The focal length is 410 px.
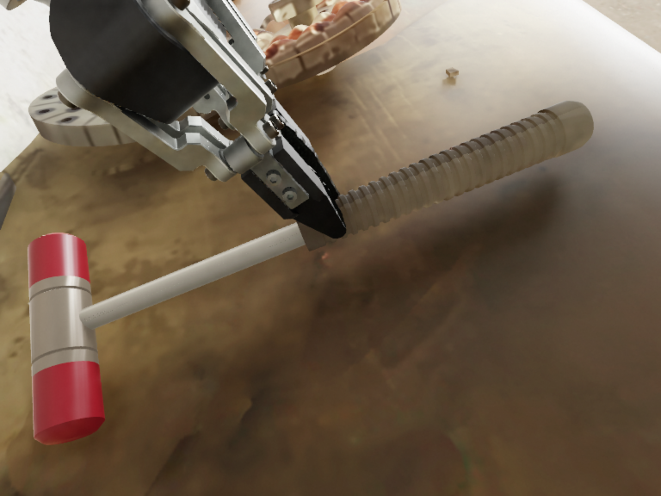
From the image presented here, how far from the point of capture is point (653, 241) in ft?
0.60

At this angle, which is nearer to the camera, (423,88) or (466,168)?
(466,168)

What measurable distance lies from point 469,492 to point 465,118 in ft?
0.67

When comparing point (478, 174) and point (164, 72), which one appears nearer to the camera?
point (164, 72)

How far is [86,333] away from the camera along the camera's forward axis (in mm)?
190

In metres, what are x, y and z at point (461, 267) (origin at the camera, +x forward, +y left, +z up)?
(0.196, -0.063, -0.009)

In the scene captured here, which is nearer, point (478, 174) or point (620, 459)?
point (620, 459)

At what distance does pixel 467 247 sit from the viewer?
0.20 metres

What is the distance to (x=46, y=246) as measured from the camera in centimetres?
20.2

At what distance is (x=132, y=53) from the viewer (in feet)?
0.32

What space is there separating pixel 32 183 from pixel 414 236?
0.27 m

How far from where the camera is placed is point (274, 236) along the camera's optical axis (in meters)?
0.20

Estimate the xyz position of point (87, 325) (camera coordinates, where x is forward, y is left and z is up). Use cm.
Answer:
(19.2, 11.5, -3.6)

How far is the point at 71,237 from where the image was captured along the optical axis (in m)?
0.21

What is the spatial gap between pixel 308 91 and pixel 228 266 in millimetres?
173

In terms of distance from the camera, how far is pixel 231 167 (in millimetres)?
135

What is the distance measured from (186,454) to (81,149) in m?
0.26

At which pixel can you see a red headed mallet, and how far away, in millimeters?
[75, 373], 177 millimeters
